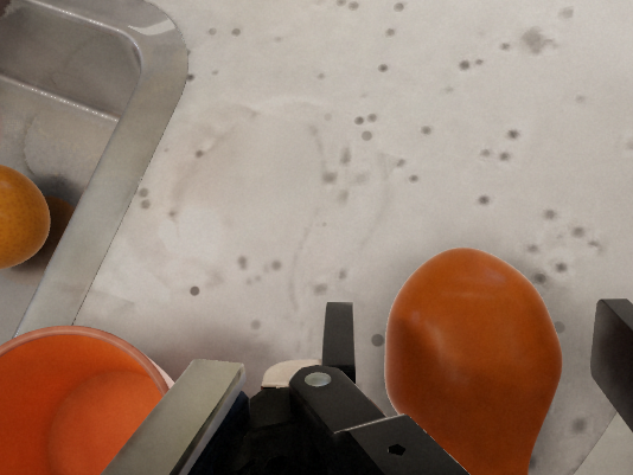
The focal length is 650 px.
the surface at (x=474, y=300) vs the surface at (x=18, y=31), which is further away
The surface at (x=18, y=31).
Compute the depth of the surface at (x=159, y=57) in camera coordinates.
Approximately 215 millimetres.
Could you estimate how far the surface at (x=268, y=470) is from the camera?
Approximately 119 millimetres.
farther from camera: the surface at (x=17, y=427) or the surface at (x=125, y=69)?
The surface at (x=125, y=69).
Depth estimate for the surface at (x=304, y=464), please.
Approximately 119 millimetres.
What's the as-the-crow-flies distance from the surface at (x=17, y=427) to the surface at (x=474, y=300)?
Approximately 125 millimetres.
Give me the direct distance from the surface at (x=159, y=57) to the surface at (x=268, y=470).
Approximately 146 millimetres.
